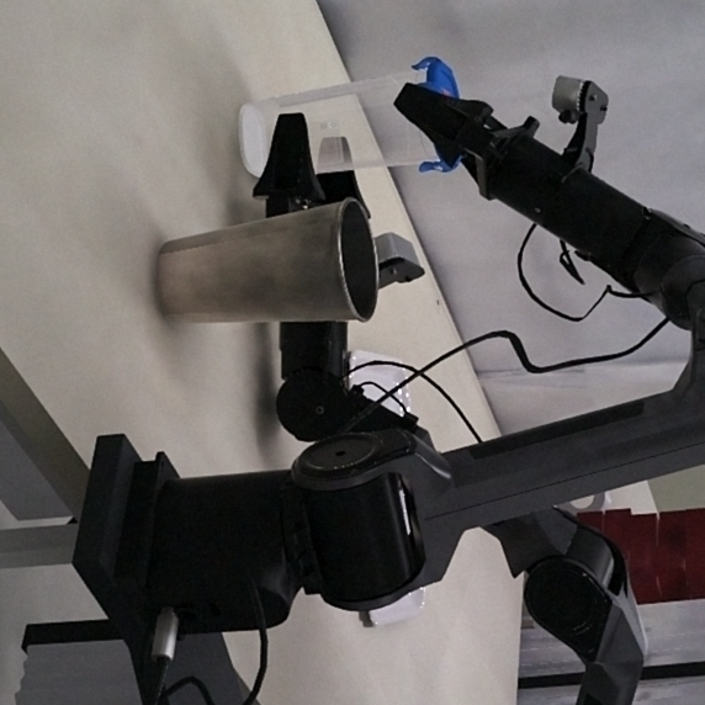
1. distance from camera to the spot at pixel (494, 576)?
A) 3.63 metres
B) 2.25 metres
B)
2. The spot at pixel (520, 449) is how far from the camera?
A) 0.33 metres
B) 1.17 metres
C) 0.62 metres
B)
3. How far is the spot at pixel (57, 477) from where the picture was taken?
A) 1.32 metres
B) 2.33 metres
A)
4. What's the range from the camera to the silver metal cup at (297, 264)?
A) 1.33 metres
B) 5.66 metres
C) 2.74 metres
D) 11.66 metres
A)
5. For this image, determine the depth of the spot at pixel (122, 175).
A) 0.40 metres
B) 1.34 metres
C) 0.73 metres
B)
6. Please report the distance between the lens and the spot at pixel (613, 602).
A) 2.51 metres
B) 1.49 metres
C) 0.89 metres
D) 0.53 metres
B)
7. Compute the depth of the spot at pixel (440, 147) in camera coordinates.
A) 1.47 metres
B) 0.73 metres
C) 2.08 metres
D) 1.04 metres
A)
